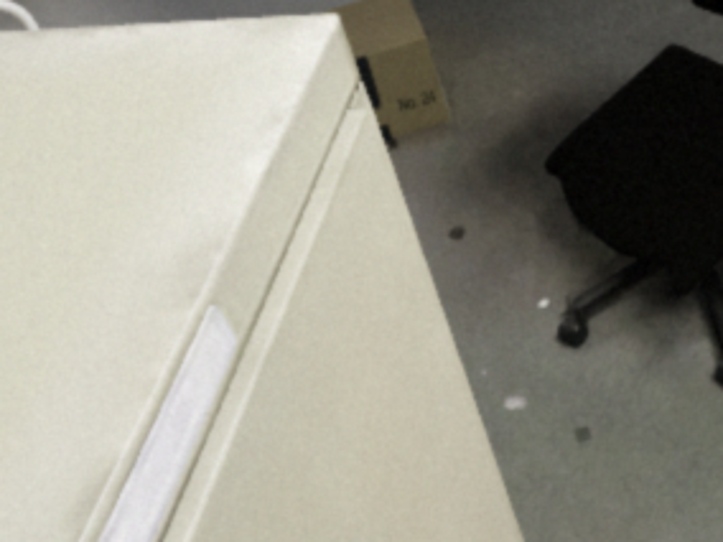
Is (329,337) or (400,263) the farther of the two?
(400,263)

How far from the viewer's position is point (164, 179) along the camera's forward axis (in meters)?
0.29

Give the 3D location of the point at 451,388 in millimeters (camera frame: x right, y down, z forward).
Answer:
(38, 49, 422)

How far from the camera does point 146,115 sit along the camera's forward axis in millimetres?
313

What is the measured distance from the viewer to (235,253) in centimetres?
26.6

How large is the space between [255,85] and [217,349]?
92 millimetres

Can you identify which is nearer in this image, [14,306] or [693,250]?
[14,306]

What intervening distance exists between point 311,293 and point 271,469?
5.2 cm

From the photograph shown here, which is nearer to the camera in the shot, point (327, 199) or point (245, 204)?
point (245, 204)

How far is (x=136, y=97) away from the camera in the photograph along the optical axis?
0.32 meters

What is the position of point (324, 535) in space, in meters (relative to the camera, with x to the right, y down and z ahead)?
(-0.011, 0.079, 0.304)

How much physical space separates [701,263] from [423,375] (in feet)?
5.00

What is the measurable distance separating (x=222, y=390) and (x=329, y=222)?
6.9 cm

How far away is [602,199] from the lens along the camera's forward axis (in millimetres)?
1965

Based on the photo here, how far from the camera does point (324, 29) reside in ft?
1.05

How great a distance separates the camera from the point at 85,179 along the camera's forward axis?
0.30 metres

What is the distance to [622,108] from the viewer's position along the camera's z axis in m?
2.14
